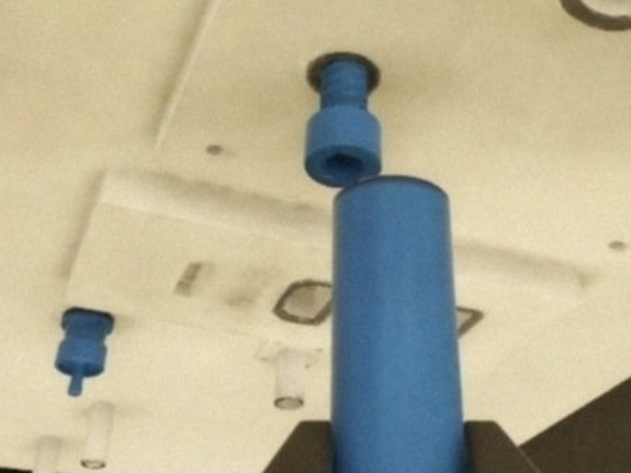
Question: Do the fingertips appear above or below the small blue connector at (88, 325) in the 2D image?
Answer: In the 2D image, the fingertips are below the small blue connector at (88, 325).

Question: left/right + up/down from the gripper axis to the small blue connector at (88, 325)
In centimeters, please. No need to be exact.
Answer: The sideways and vertical offset from the gripper's axis to the small blue connector at (88, 325) is 8 centimeters left and 8 centimeters down.

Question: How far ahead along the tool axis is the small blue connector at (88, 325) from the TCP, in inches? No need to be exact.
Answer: About 4 inches, forward only.

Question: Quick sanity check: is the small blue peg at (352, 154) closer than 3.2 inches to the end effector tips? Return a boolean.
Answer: True

